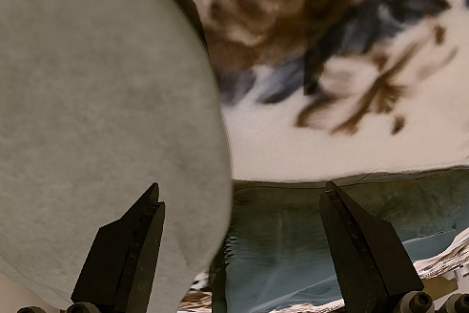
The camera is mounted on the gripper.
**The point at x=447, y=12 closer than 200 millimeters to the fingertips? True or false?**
True

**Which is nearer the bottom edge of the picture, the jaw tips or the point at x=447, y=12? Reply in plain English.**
The jaw tips are nearer the bottom of the picture than the point at x=447, y=12.

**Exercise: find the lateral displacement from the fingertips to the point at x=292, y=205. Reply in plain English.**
33 millimeters to the right to line up with the point at x=292, y=205.

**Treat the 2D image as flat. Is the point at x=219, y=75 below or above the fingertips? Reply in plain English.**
In the 2D image, the point at x=219, y=75 is above the fingertips.

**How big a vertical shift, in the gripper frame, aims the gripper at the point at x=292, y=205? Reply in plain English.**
Roughly 50 millimeters down.

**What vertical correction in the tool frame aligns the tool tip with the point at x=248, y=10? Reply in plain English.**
Shift 65 millimeters up to line up.

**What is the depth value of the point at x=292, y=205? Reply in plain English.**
Depth: 178 millimeters.

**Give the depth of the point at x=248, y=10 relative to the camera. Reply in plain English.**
Close to 98 millimeters.

